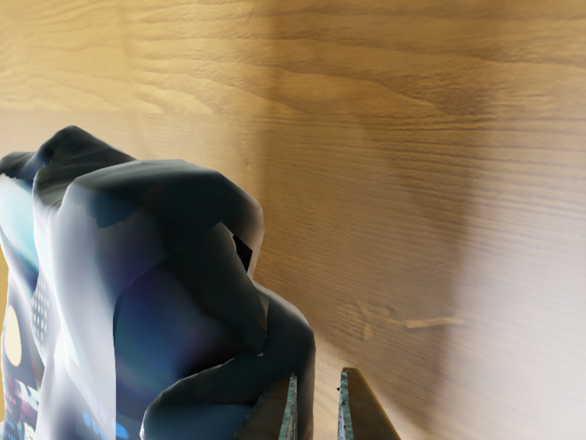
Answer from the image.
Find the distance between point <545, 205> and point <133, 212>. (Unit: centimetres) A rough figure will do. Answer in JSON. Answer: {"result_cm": 16}
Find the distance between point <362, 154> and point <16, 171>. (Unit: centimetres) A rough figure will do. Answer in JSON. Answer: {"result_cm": 15}
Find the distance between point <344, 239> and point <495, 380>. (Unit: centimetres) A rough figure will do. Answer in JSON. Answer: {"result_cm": 10}
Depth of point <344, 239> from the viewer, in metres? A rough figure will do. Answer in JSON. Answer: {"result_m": 0.27}
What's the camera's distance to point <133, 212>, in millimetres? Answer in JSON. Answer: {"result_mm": 95}
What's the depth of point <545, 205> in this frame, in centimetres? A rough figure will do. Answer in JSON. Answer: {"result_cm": 19}
